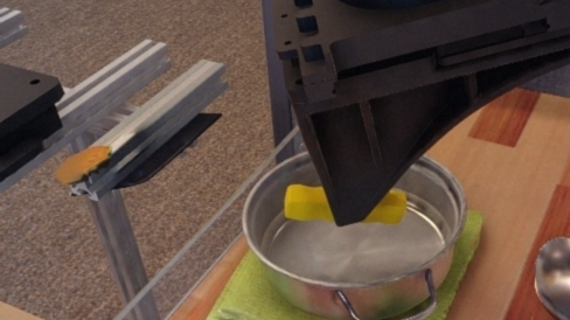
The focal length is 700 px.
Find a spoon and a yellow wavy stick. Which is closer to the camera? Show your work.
Spoon: pixel (560, 273), depth ≈ 32.0 cm
Yellow wavy stick: pixel (310, 207), depth ≈ 29.0 cm
Compare the depths: 29.0 < 32.0
Closer: yellow wavy stick
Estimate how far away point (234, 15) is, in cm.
174.1
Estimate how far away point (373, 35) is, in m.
0.21
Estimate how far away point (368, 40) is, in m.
0.21
